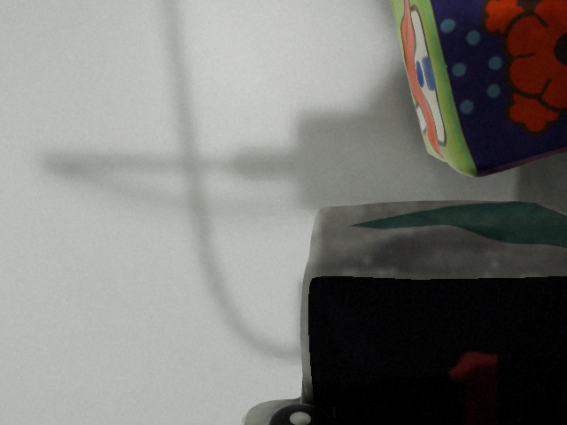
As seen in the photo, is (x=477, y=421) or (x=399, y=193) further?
(x=399, y=193)

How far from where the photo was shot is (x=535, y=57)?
0.677ft

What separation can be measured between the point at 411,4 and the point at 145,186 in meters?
0.148

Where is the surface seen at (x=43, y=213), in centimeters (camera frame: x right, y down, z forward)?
(-11.4, 0.1, 30.7)

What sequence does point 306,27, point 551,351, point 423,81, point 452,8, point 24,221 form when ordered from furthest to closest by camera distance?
point 24,221
point 306,27
point 423,81
point 452,8
point 551,351

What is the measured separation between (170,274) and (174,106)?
0.080 meters

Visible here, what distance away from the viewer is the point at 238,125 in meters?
0.295

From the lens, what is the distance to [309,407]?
12.0 centimetres

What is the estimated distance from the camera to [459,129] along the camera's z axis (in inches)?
8.39

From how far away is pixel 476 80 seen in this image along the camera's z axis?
209 millimetres

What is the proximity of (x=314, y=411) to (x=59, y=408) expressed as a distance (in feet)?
0.809

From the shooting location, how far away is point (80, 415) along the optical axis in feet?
1.069

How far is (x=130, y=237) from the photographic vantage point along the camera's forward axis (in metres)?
0.307

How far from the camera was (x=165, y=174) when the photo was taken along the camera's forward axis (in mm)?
301

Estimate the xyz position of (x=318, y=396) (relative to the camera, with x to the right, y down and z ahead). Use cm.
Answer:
(0.7, 3.6, 12.5)

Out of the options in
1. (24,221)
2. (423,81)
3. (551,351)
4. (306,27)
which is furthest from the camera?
(24,221)

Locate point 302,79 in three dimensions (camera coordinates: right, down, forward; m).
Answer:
(0.009, -0.061, 0.289)

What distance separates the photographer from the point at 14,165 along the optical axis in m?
0.304

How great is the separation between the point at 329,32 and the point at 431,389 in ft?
0.651

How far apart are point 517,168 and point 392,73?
0.240ft

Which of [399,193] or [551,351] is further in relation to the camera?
[399,193]

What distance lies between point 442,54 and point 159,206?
0.505 ft

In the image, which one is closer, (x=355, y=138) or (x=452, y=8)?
(x=452, y=8)
